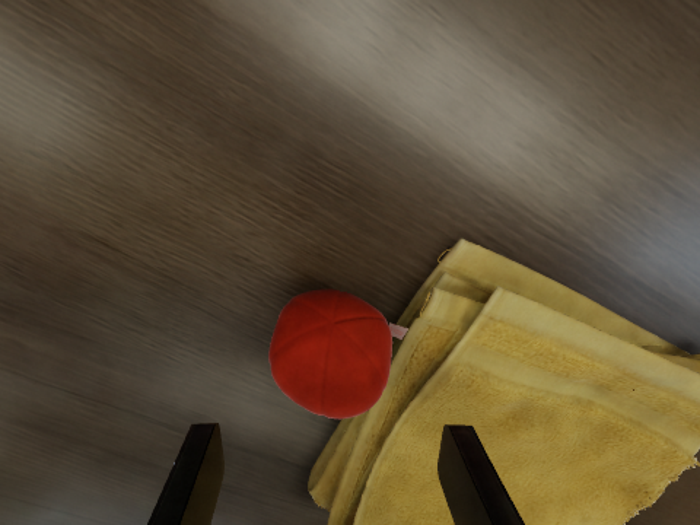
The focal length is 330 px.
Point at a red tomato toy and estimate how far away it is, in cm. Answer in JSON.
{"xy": [333, 336], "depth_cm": 11.8}
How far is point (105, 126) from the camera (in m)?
0.132
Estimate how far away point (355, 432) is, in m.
0.173
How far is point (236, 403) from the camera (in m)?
0.181
